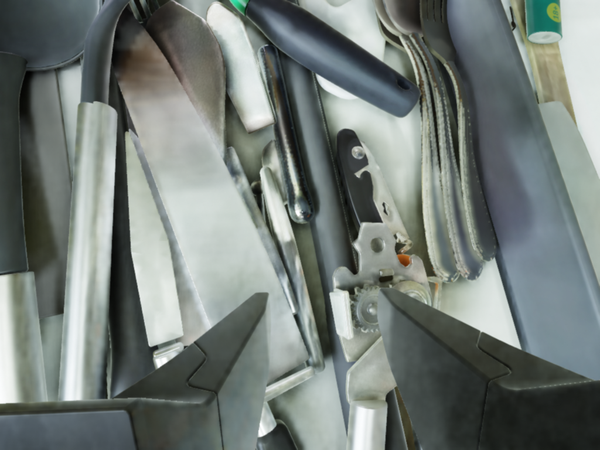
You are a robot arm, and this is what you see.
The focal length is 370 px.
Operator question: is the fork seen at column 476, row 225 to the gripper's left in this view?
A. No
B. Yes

A. No

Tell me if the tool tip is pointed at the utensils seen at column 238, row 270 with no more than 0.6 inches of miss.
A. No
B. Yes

A. No

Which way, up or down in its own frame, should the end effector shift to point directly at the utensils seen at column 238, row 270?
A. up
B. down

B. down

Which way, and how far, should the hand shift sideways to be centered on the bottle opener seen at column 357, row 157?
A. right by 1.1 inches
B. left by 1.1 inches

A. right by 1.1 inches

